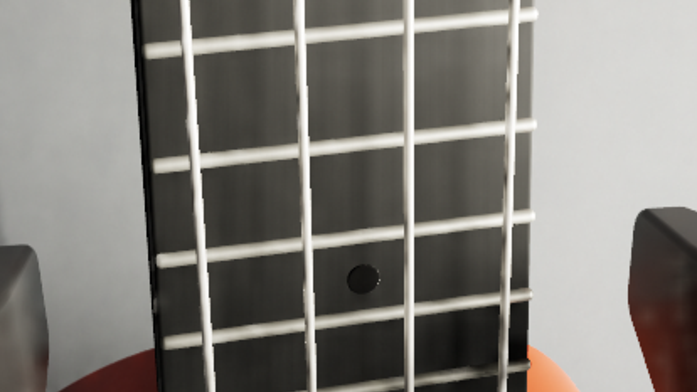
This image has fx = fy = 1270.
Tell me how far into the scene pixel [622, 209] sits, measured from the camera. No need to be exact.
Around 20 cm.
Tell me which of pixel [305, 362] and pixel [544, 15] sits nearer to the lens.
Pixel [305, 362].
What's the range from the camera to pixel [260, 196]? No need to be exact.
Around 10 cm.
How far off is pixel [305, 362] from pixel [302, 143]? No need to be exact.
Around 2 cm.
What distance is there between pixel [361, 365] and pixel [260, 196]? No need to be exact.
Around 2 cm.
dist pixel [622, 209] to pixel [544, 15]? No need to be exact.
Around 3 cm.
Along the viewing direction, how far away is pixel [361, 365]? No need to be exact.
Around 11 cm.
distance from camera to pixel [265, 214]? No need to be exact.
Around 10 cm.
